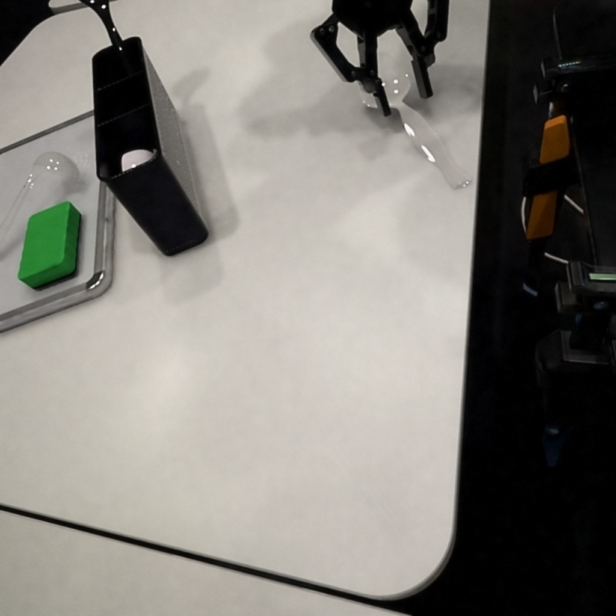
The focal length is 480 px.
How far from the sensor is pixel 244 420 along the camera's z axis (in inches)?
15.19

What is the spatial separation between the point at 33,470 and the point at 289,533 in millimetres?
240

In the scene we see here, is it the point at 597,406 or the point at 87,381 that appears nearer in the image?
the point at 87,381

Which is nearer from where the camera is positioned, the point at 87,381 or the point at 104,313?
the point at 87,381

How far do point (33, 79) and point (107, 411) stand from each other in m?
0.748

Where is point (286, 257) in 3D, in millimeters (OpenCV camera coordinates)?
(-21, -49, 468)

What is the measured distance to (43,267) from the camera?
507 mm

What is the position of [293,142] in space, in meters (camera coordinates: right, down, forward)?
(-0.016, -0.191, 0.561)

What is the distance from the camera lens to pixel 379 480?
33.2 centimetres

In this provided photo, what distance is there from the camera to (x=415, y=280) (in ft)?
1.350

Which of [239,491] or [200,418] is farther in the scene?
[200,418]

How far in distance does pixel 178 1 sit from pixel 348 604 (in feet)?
3.216

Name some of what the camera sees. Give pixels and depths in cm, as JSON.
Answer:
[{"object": "black spoon", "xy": [122, 51], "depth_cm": 57.1}, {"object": "black open box", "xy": [138, 117], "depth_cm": 48.3}, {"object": "green eraser", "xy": [52, 248], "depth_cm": 52.1}, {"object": "clear spoon", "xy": [428, 139], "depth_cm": 48.9}]

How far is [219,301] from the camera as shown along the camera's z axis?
0.461 metres

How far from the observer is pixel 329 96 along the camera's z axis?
1.939 ft

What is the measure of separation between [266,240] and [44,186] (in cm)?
35.9

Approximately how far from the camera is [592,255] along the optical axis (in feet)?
1.169

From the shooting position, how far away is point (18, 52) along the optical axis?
0.974 metres
